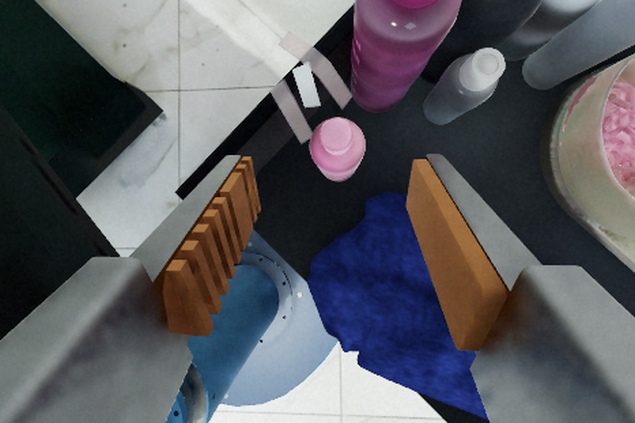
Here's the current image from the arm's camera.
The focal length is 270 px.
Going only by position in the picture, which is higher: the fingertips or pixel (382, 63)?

In the picture, pixel (382, 63) appears higher than the fingertips.

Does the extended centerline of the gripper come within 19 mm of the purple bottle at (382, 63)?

No

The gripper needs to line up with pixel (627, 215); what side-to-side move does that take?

Should be 197 mm right.

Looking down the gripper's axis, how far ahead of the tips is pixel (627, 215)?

About 94 mm.

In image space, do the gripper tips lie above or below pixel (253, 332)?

The gripper tips appear above pixel (253, 332) in the image.

